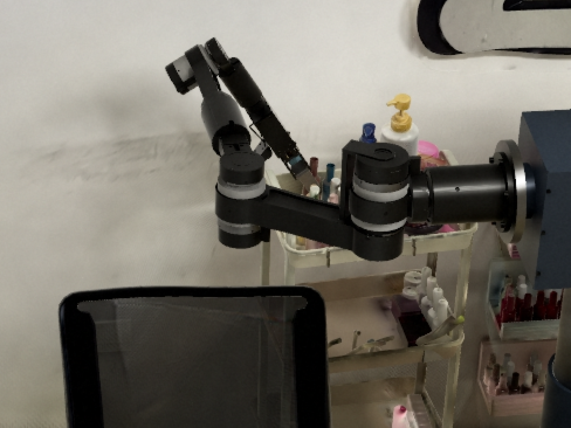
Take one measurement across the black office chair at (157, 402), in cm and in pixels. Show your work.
Actual size ≈ 46.2 cm
Edge pixels: (65, 408), (329, 391)
Apparent size = sqrt((329 - 65)^2 + (408 - 391)^2) = 265 px
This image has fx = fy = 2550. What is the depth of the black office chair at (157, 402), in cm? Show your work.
Distance = focal length * actual size / apparent size = 2550 * 46.2 / 265 = 444.6 cm
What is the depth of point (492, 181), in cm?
403.2
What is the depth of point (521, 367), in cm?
521.5
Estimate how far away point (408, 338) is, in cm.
476.2
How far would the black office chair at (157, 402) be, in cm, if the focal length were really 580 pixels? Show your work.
Distance = focal length * actual size / apparent size = 580 * 46.2 / 265 = 101.1 cm
